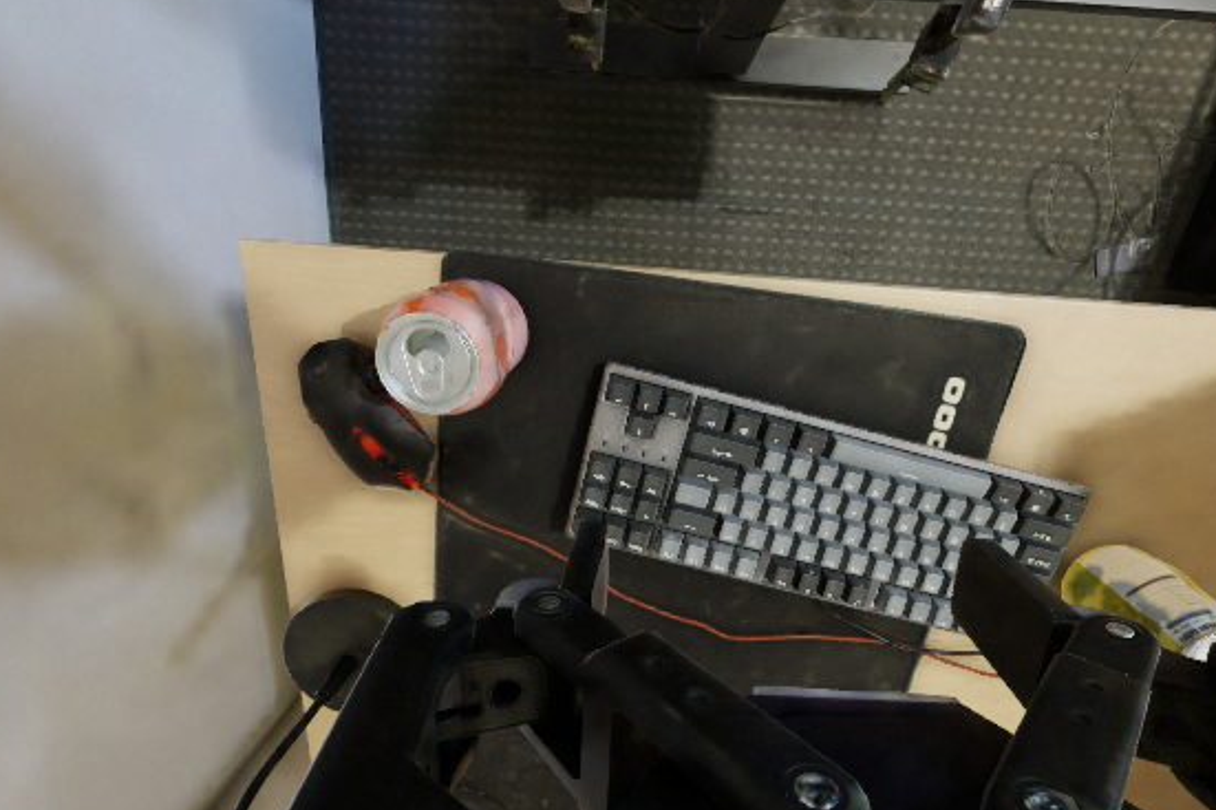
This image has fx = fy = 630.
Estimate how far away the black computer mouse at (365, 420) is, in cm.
44.3
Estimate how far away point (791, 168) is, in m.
1.108
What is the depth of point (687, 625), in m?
0.514
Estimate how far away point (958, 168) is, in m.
1.097
